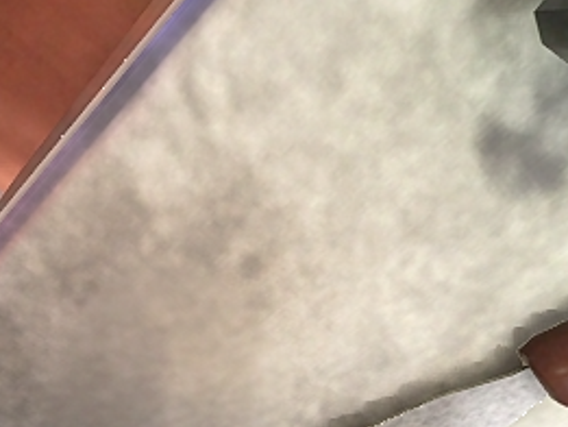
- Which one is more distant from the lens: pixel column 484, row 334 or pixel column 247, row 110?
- Pixel column 484, row 334.
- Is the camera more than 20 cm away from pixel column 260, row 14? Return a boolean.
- False
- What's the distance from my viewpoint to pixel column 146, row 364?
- 11.6 cm.
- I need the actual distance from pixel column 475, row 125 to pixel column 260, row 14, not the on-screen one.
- 5.1 cm.
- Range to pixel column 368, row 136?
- 11.2 cm.
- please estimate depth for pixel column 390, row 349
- 13.5 cm.
